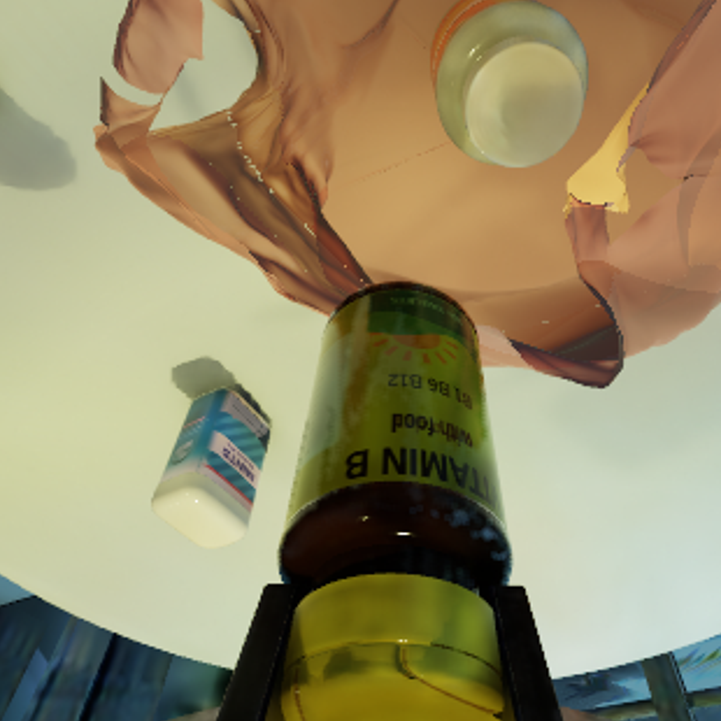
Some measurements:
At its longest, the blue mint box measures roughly 9.5 centimetres.
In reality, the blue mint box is 5.9 centimetres wide.
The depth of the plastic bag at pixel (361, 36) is 24.1 centimetres.
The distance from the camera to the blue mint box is 34.1 centimetres.
